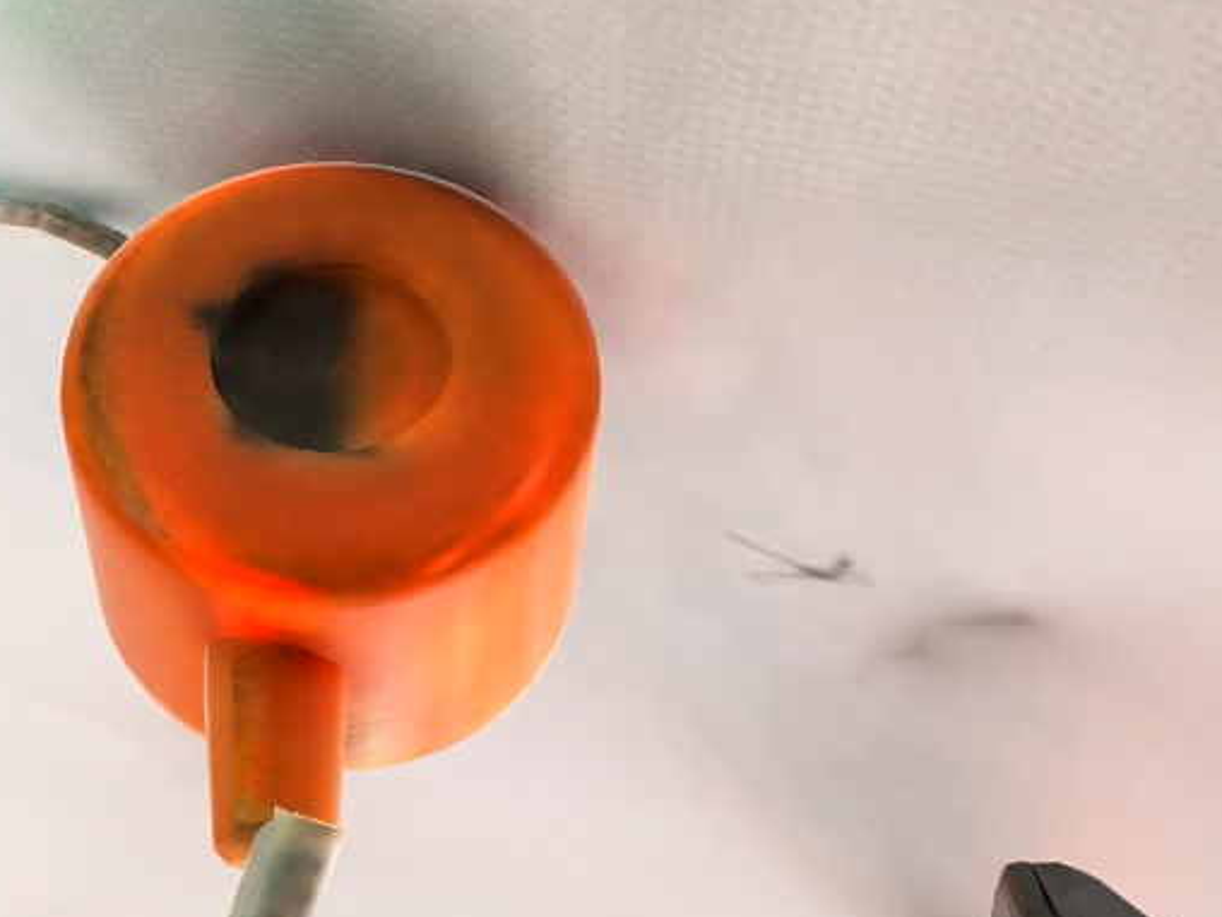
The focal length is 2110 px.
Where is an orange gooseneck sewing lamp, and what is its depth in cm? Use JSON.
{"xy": [244, 424], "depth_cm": 14.6}
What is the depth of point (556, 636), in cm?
16.4
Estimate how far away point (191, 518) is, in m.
0.14
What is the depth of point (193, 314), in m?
0.15
